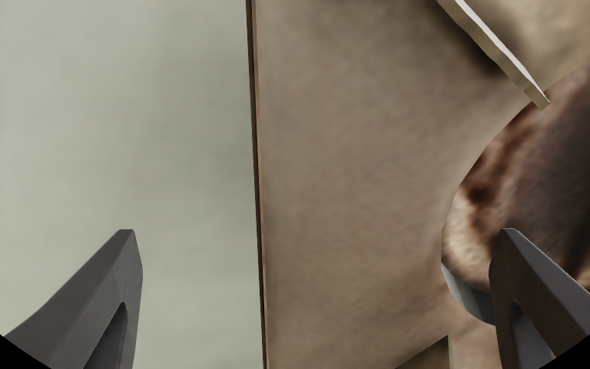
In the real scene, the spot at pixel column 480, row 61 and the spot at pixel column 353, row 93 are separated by one inch, point to point.
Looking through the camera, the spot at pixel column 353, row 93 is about five inches away.
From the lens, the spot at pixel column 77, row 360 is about four inches away.
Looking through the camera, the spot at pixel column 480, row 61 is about five inches away.
